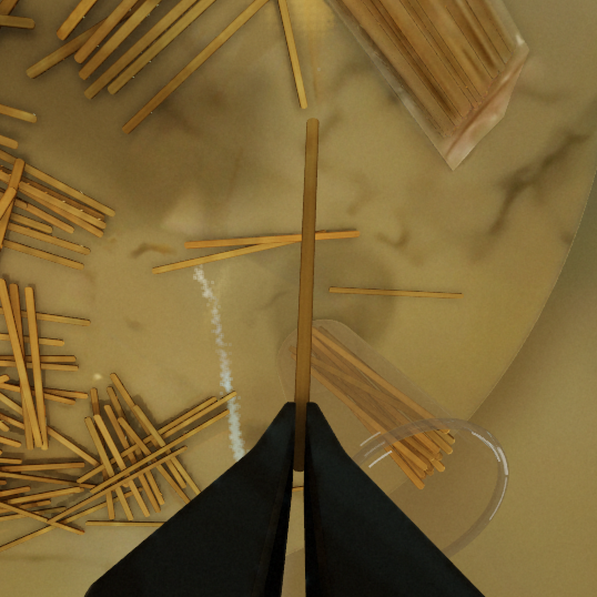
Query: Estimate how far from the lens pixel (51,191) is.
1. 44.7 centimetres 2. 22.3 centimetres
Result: 2.
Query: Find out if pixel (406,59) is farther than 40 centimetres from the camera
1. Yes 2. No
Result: 2.
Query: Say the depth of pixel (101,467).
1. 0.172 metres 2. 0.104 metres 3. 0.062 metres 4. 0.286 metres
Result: 4.
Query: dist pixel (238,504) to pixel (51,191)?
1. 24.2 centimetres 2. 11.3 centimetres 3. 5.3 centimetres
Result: 1.
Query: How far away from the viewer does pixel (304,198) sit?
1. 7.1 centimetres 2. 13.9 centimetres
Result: 2.
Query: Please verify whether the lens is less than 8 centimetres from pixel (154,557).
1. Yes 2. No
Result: 1.
